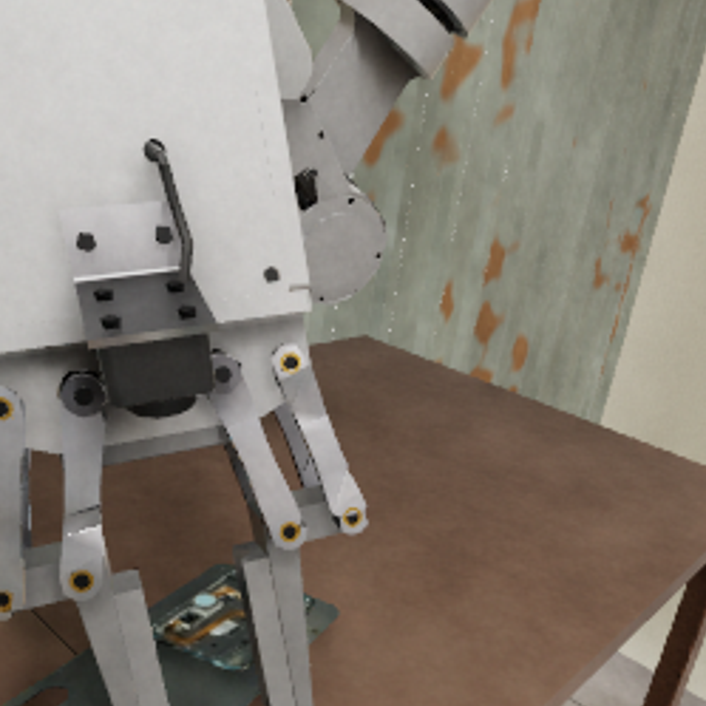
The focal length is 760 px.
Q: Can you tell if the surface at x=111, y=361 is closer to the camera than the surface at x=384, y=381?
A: Yep
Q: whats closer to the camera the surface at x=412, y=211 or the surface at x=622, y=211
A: The surface at x=412, y=211
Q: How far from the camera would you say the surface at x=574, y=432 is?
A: Around 65.6 centimeters
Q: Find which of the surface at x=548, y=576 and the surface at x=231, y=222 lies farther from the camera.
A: The surface at x=548, y=576
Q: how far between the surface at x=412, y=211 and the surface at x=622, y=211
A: Around 73.2 centimeters
